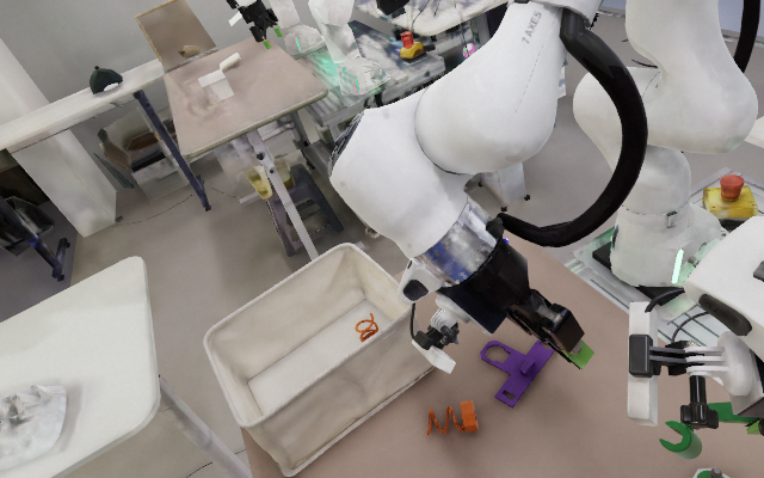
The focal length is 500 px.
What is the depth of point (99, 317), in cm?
117.8
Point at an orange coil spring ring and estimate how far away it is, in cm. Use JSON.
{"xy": [467, 405], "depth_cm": 68.1}
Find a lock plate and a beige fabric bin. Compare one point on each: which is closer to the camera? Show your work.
Lock plate: at (540, 355), depth ≈ 74.6 cm
Beige fabric bin: at (277, 387), depth ≈ 83.5 cm
Comparison: 74.6 < 83.5
Closer to the camera: lock plate
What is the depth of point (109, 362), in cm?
104.7
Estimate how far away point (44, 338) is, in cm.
117.5
